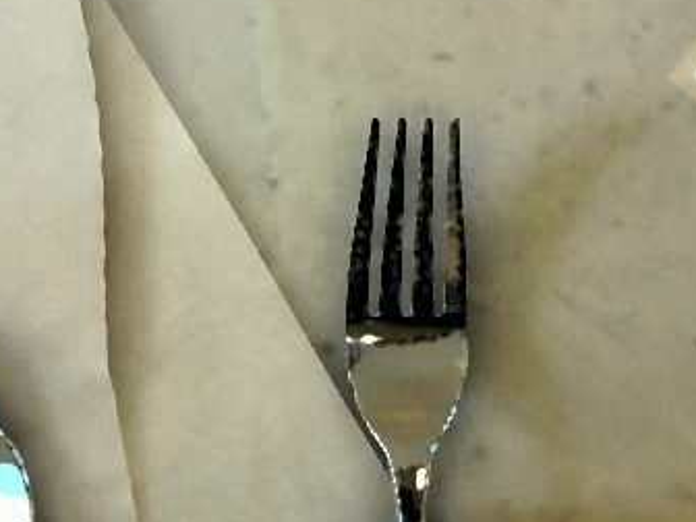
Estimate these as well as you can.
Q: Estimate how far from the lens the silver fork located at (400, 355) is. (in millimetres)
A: Around 202 mm
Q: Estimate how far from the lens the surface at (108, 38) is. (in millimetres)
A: Around 207 mm
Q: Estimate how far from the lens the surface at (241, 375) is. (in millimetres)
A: Around 213 mm
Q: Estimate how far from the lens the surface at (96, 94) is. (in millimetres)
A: Around 209 mm
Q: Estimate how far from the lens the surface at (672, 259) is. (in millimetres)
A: Around 206 mm
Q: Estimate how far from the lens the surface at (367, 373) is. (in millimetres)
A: Around 200 mm
